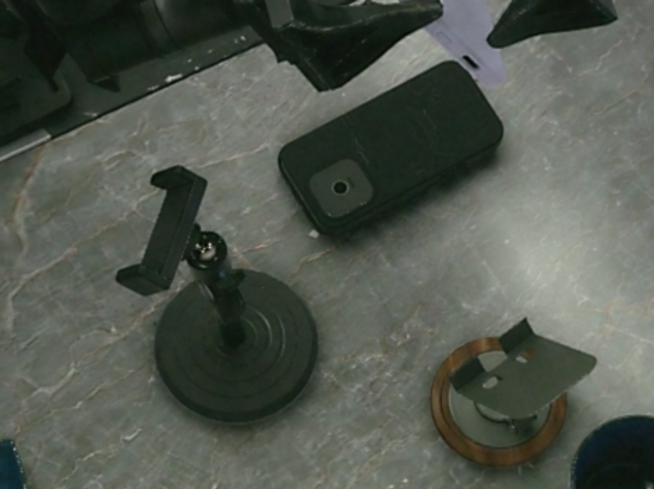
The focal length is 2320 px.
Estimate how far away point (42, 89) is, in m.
1.66
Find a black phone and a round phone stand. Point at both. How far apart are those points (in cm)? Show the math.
Black phone: pixel (352, 159), depth ≈ 164.1 cm
Round phone stand: pixel (499, 407), depth ≈ 149.6 cm
Offset across the image ≈ 20.1 cm
Depth offset = 164.1 - 149.6 = 14.5 cm
Straight-line distance = √(offset across the image² + depth offset²) = √(20.1² + 14.5²) = 24.8 cm
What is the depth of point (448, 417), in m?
1.60
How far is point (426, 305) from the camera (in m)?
1.64
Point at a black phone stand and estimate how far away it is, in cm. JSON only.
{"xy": [214, 355], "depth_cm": 159.5}
